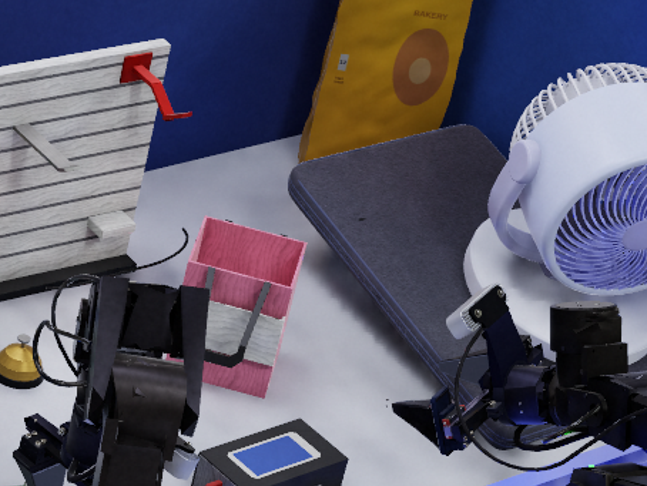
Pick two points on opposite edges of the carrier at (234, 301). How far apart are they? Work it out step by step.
Real size ≈ 16.2 cm
Endpoints: (213, 384), (254, 228)
Apparent size = √((254 − 213)² + (384 − 228)²) = 161 px
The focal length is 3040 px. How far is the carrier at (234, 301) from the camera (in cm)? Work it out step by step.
Depth = focal length × real size / apparent size = 3040 × 16.2 / 161 = 305.9 cm
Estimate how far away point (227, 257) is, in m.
3.073
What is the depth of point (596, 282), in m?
3.072
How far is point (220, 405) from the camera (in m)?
3.028
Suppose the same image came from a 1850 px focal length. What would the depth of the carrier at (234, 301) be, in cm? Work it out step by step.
Depth = focal length × real size / apparent size = 1850 × 16.2 / 161 = 186.1 cm
